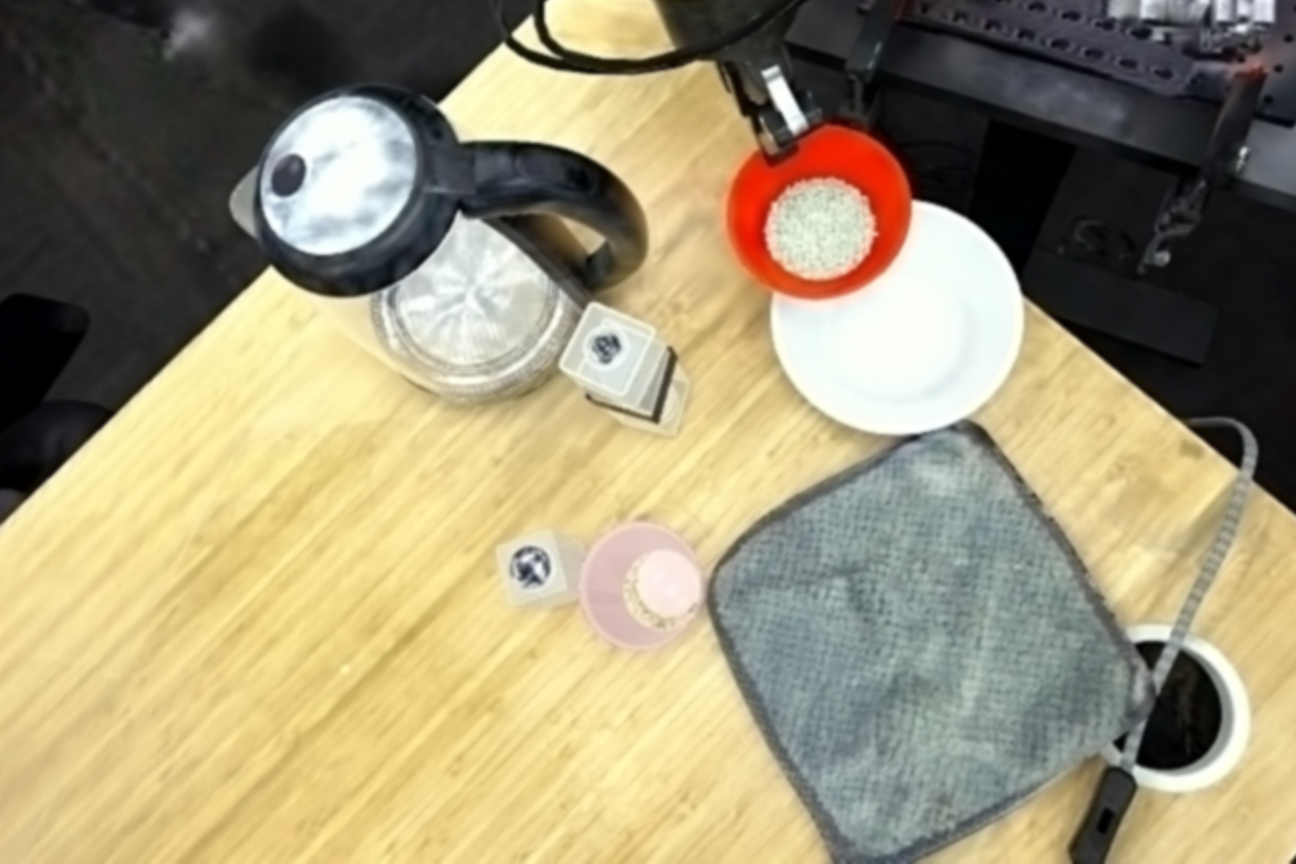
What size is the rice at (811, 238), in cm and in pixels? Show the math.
Real span ≈ 6.7 cm
Edge pixels: (787, 269), (852, 188)
Span in the image = √((852 − 787)² + (269 − 188)²) = 104 px
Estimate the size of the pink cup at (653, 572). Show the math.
Real span ≈ 7.7 cm
Edge pixels: (594, 631), (686, 540)
Span in the image = √((686 − 594)² + (631 − 540)²) = 129 px
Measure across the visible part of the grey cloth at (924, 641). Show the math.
Real span ≈ 22.6 cm
Edge pixels: (761, 734), (1077, 555)
Span in the image = √((1077 − 761)² + (734 − 555)²) = 363 px
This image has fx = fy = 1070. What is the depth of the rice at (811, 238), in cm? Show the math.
Distance = focal length × real span ÷ span in the image = 1070 × 6.7 ÷ 104 = 68.9 cm
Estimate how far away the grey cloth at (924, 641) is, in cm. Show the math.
Distance = focal length × real span ÷ span in the image = 1070 × 22.6 ÷ 363 = 66.6 cm
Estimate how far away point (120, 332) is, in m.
1.734
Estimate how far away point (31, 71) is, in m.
1.929
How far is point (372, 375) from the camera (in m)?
0.802
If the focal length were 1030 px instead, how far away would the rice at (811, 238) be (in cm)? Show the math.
Distance = focal length × real span ÷ span in the image = 1030 × 6.7 ÷ 104 = 66.4 cm
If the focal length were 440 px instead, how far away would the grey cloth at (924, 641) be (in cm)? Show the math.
Distance = focal length × real span ÷ span in the image = 440 × 22.6 ÷ 363 = 27.4 cm
